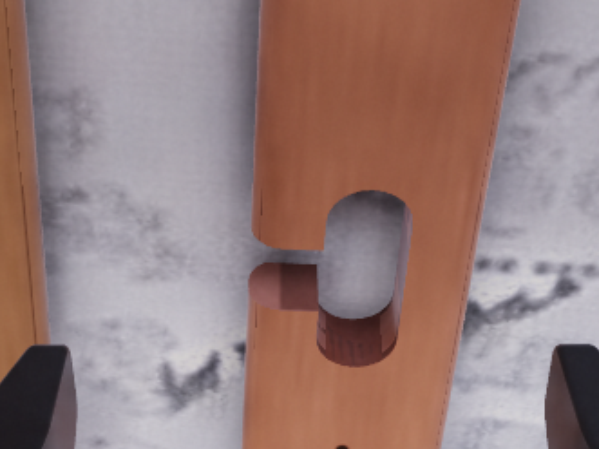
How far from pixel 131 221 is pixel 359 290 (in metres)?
0.03

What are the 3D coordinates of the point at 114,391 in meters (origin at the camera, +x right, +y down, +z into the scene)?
(-0.027, 0.024, 0.208)

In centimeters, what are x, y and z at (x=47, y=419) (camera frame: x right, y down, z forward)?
(-2.4, 1.8, 13.6)

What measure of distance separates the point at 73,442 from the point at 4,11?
0.155 feet

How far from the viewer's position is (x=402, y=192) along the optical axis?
17.2cm

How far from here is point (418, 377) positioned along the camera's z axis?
0.633ft

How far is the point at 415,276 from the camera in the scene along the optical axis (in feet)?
0.59

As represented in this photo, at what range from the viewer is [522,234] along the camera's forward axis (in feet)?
0.62

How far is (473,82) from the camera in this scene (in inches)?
6.35

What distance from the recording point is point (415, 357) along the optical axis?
190 mm

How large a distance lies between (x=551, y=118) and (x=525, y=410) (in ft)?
0.17

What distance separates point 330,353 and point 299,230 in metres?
0.02

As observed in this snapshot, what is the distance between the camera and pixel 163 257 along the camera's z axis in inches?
7.50

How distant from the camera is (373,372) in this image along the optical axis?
19.2 cm

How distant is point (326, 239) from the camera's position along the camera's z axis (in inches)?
7.43

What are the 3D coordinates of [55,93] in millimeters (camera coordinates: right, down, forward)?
(-30, -16, 173)

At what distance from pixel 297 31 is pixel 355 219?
3.7 centimetres
